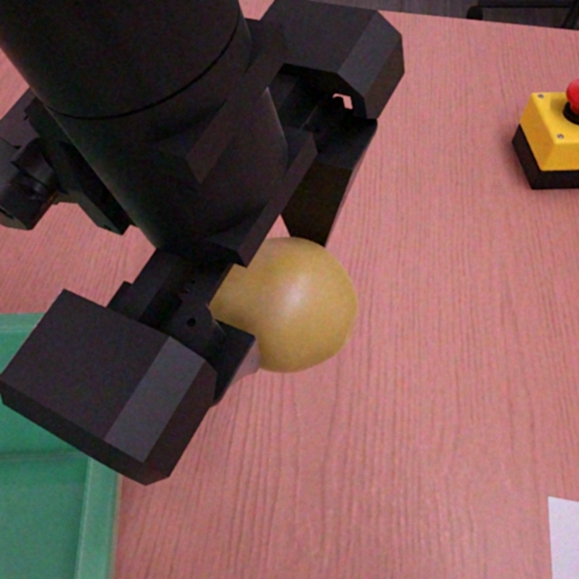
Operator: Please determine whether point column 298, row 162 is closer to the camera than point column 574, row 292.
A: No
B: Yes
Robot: B
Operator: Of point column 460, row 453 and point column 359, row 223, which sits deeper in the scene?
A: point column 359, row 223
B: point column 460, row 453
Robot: A
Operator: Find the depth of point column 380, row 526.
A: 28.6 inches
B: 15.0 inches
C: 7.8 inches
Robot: B
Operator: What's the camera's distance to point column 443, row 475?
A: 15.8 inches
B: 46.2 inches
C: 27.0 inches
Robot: A
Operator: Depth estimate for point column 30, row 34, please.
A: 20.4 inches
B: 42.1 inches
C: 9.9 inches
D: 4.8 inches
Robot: D
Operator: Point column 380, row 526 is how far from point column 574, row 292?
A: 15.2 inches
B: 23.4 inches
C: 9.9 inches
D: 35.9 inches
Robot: C
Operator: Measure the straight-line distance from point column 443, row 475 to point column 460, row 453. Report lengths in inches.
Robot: 0.8 inches
